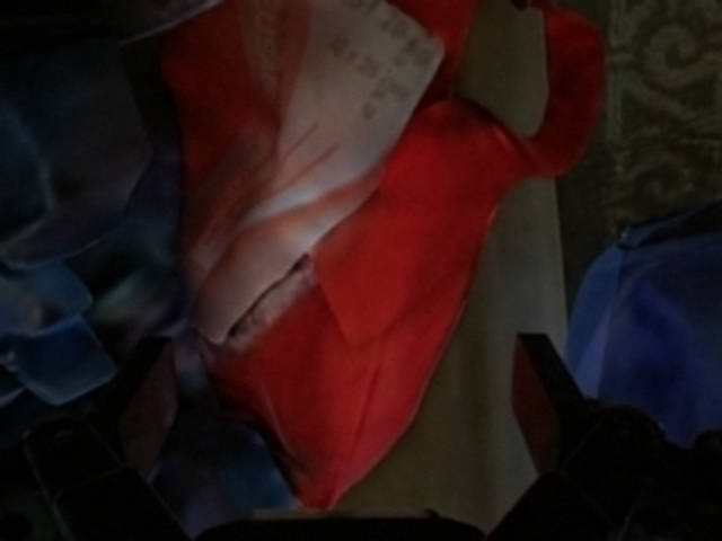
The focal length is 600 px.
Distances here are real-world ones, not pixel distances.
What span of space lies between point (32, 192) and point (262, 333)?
14.3 cm

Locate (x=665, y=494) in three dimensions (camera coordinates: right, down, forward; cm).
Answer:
(5.2, 3.8, 10.3)

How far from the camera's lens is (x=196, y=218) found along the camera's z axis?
31.4 centimetres

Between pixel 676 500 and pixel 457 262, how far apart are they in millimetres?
212

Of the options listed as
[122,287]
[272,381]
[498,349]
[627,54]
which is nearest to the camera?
[122,287]

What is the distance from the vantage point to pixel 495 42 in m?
0.379

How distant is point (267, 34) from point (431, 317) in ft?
0.526

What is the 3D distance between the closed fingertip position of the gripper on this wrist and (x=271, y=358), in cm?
15.7

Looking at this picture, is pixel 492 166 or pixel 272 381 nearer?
pixel 492 166

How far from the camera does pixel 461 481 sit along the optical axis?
363 millimetres

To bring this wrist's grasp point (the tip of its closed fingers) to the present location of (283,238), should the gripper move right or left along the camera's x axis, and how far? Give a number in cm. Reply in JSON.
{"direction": "left", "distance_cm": 3.2}

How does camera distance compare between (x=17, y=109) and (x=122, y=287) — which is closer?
(x=17, y=109)

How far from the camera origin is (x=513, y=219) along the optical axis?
1.347ft

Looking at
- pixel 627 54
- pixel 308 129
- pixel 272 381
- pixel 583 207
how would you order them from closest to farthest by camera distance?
pixel 308 129 < pixel 272 381 < pixel 627 54 < pixel 583 207

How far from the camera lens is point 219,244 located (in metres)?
0.305

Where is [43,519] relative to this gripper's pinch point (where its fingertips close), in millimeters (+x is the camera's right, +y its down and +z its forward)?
(-51, 23, -60)

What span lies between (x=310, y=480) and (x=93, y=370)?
0.544 ft

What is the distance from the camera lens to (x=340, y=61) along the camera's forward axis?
9.10 inches

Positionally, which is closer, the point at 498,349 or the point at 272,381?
the point at 272,381

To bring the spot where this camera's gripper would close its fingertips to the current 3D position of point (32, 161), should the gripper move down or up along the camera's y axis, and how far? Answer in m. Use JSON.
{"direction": "up", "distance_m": 0.054}

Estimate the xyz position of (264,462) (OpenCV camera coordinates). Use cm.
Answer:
(-5.1, 10.1, 31.7)

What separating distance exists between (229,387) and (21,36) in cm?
22.4

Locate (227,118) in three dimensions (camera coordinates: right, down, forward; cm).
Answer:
(-6.1, -6.9, 27.3)

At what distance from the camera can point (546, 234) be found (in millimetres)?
563

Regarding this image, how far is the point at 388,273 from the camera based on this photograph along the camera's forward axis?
29.1 cm

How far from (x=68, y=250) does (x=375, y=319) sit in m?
0.140

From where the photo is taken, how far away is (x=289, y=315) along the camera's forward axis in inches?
12.04
